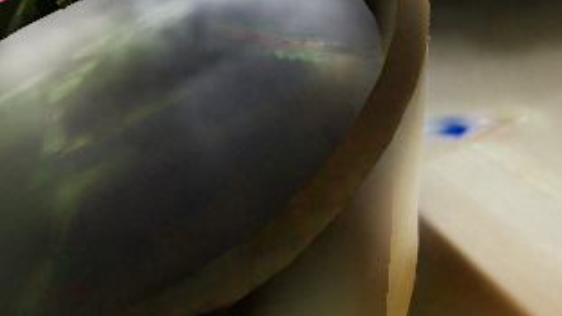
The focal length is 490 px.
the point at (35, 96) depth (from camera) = 6.3 in
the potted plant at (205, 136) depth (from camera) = 4.9 in
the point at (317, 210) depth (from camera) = 3.2 in
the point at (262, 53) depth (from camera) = 5.8 in
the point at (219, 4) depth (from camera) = 7.2 in
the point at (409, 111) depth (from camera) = 3.8 in
